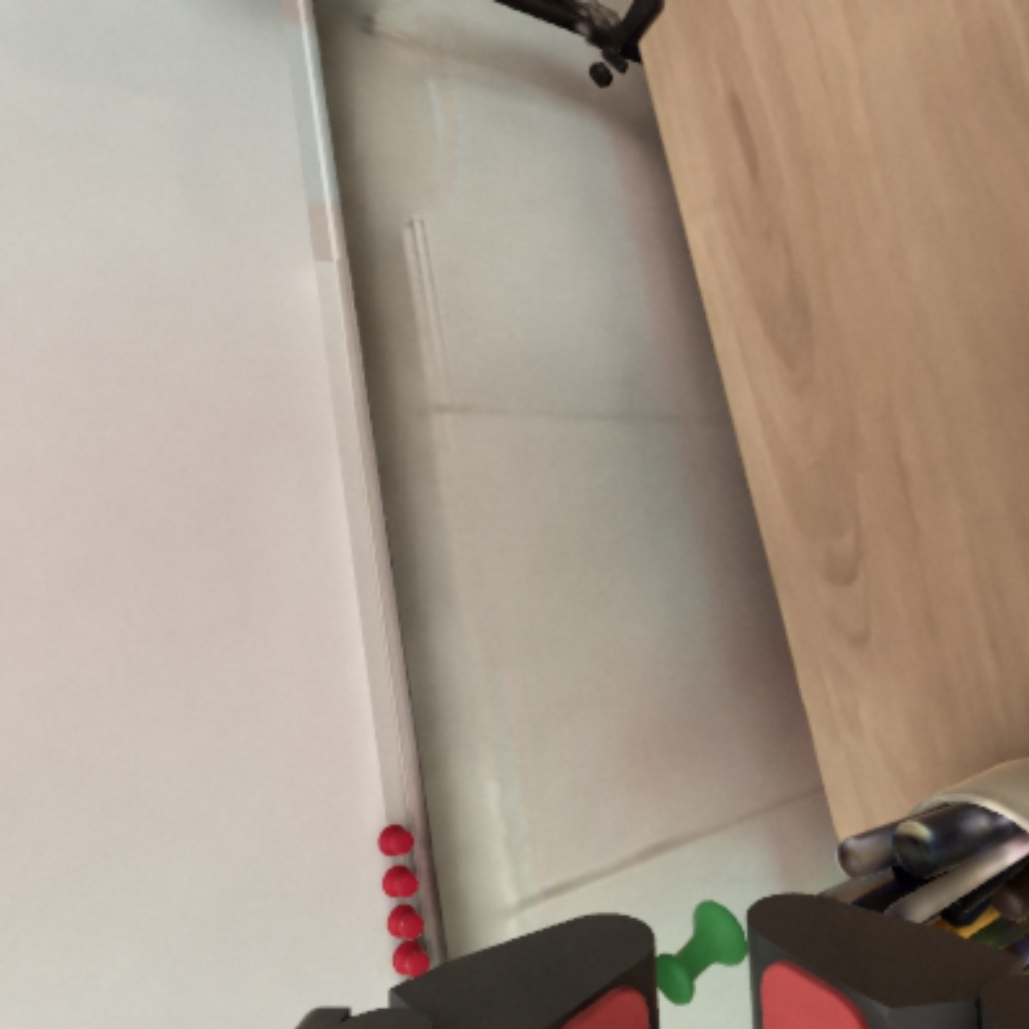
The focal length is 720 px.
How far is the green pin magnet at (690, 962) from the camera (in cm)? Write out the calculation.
True size ≈ 2.3 cm
Edges: (662, 991), (735, 918)
Size in the image = sqrt((735 - 662)^2 + (991 - 918)^2) = 103 px
Distance from the camera = focal length * true size / size in the image = 720 * 2.3 / 103 = 16.1 cm
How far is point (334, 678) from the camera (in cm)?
38.8
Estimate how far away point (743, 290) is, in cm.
48.5
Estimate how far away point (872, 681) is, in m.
0.417
